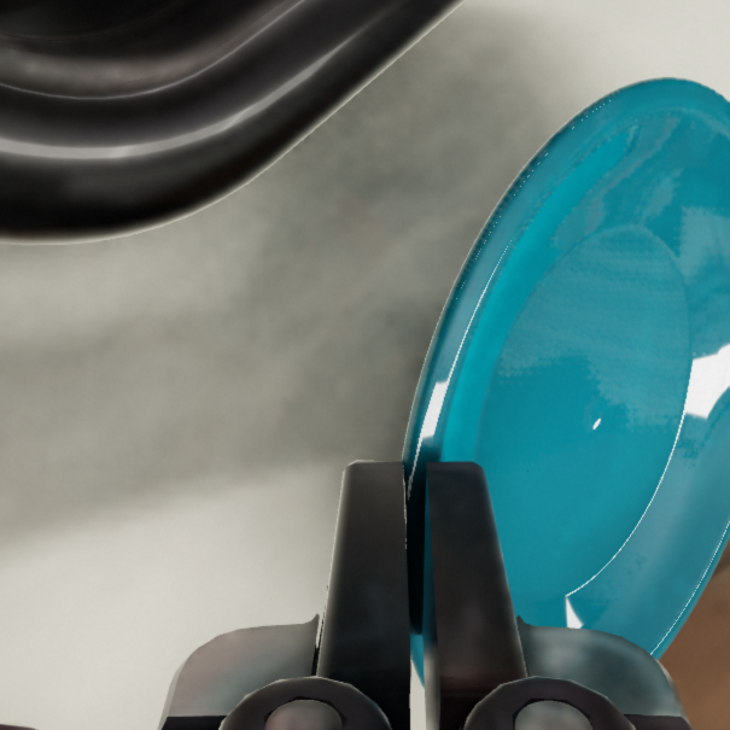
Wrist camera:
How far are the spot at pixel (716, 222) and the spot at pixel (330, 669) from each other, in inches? 4 in
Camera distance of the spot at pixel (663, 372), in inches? 6 in
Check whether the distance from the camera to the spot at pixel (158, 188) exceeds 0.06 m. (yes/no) yes
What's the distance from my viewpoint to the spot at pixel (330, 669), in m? 0.07 m
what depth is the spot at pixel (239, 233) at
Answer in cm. 11 cm
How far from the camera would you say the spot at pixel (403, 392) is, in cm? 14 cm
